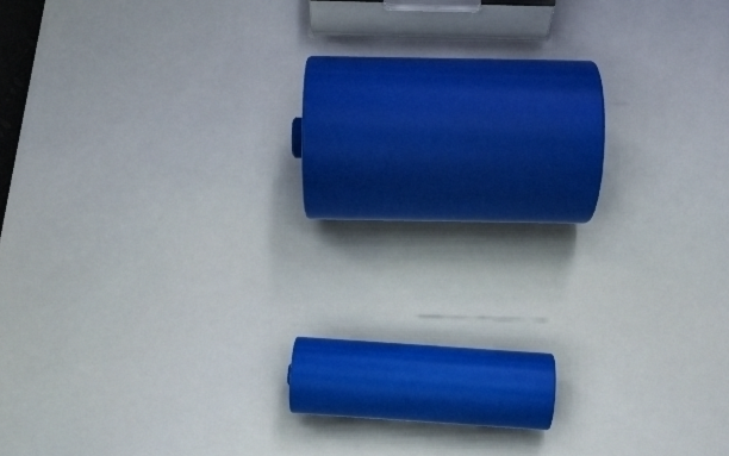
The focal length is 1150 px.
Find out if the spot at <461, 35> is farther than 65 centimetres from the camera
Write 1 for yes and 0 for no.
Answer:
0
How much distance lies between the large blue cylinder seen at <444, 158> and the spot at <443, 141>, point to point?
Answer:
About 0.3 centimetres.
Find the distance between the large blue cylinder seen at <444, 158> and the camera.
Answer:
About 21.7 centimetres.
How far is the thin blue cylinder seen at <313, 370> from where the picture was taken?
Answer:
About 21.2 centimetres.
